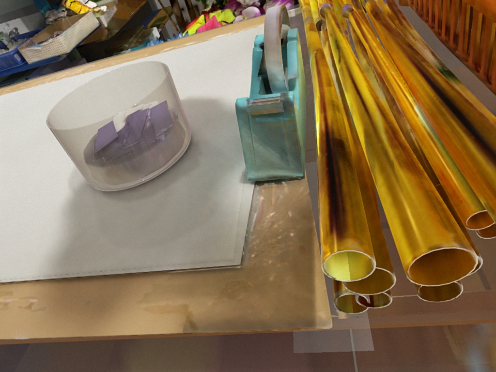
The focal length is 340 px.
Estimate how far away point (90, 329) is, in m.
0.233
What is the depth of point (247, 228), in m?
0.260
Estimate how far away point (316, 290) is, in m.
0.207
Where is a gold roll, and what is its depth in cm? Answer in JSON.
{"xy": [467, 121], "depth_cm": 17.4}
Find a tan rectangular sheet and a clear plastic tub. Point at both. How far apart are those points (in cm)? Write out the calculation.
Tan rectangular sheet: pixel (283, 269), depth ≈ 22.5 cm
Clear plastic tub: pixel (142, 104), depth ≈ 29.8 cm
Gap across the image ≈ 17.1 cm
Depth gap = 29.8 - 22.5 = 7.3 cm
Total distance = √(gap across the image² + depth gap²) = √(17.1² + 7.3²) = 18.6 cm
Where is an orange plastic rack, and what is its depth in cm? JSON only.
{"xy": [478, 9], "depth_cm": 25.3}
